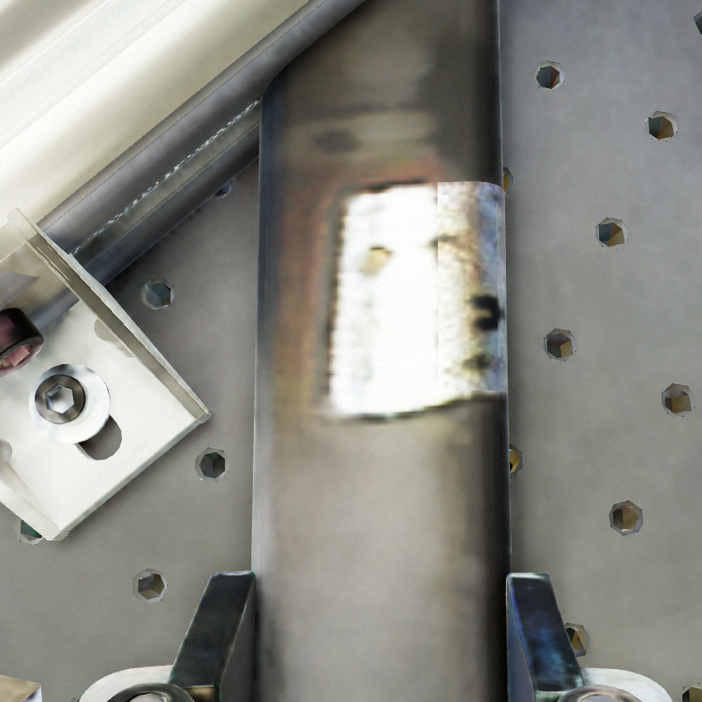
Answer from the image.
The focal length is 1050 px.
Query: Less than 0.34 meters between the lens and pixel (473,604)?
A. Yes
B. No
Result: A. Yes
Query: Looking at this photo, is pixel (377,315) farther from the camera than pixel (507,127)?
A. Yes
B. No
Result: B. No
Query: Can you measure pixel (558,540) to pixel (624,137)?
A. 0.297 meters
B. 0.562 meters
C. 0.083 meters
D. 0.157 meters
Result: C. 0.083 meters
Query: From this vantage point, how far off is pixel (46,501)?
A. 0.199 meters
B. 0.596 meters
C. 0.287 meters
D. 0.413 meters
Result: A. 0.199 meters
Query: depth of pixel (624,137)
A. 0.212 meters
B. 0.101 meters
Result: A. 0.212 meters
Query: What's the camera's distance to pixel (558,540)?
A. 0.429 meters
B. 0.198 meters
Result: B. 0.198 meters
